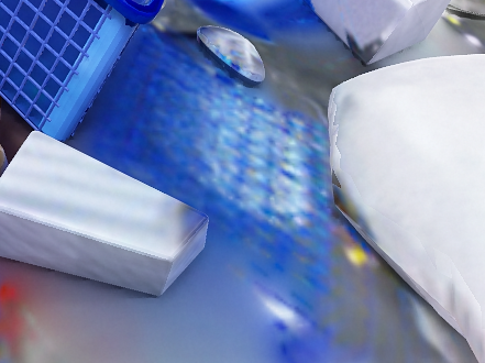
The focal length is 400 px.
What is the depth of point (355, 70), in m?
0.481
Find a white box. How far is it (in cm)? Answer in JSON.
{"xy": [141, 244], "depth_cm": 25.0}
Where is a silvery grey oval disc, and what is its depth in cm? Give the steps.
Pixel: (238, 47)
Endpoints: (201, 27), (264, 76)
Size in pixels = √((264 - 201)² + (76 - 27)²) = 80 px
Actual size ≈ 8.9 cm
Depth = focal length · actual size / size in pixels = 400 · 8.9 / 80 = 44.5 cm
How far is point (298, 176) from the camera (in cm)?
39.8
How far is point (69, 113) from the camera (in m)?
0.339
